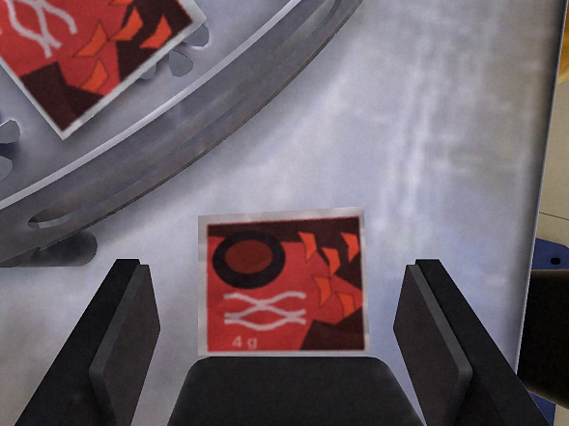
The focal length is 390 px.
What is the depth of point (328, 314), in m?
0.135
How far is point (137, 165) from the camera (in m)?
0.111
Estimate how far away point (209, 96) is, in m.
0.087
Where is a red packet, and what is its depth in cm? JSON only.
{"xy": [264, 256], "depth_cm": 13.8}
